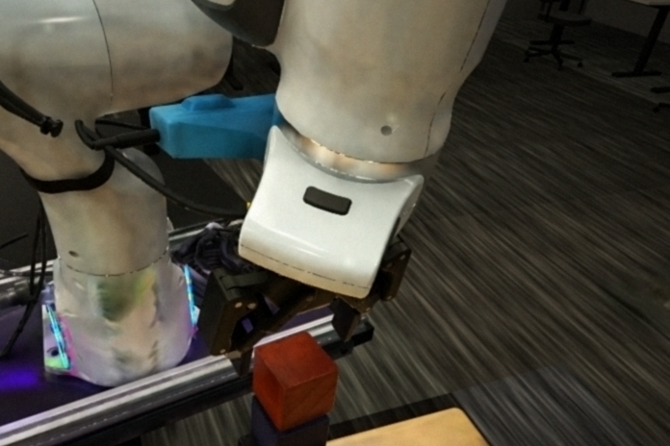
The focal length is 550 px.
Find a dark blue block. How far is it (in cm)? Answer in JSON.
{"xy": [296, 445], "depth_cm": 45.0}
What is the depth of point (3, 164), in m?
1.045
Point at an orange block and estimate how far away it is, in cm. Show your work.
Pixel: (289, 395)
Edges: (279, 339), (311, 419)
Size in pixels = √((311 - 279)² + (419 - 339)²) = 86 px
True size ≈ 7.0 cm
Distance = focal length · true size / size in pixels = 550 · 7.0 / 86 = 44.8 cm
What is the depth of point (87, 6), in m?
0.395
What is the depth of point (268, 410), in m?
0.447
